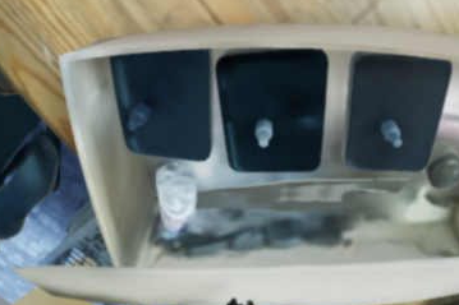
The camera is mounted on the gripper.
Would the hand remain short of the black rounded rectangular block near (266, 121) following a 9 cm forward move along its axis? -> No
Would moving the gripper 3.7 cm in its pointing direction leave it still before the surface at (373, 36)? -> Yes
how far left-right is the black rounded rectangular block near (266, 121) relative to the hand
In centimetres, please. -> 0.9 cm to the right
